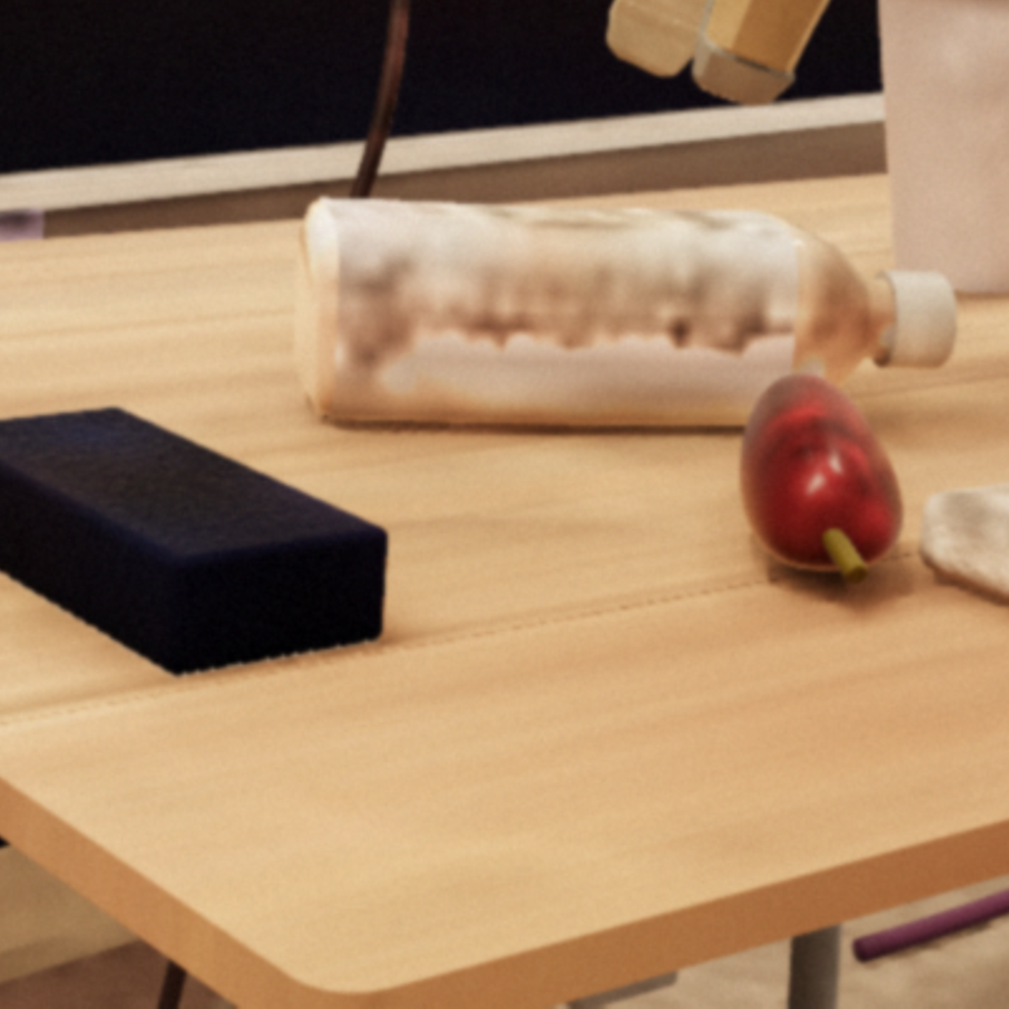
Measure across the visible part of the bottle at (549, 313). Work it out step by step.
Physical size ≈ 18.9 cm
Endpoints: (294, 307), (892, 323)
Size in the image = √((892 − 294)² + (323 − 307)²) = 598 px
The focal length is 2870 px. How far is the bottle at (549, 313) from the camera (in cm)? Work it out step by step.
Distance = focal length × physical size / size in the image = 2870 × 18.9 / 598 = 90.7 cm
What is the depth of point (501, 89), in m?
1.650
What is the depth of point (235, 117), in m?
1.520
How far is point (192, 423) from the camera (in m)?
0.869
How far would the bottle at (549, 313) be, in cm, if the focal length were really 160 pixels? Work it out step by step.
Distance = focal length × physical size / size in the image = 160 × 18.9 / 598 = 5.1 cm
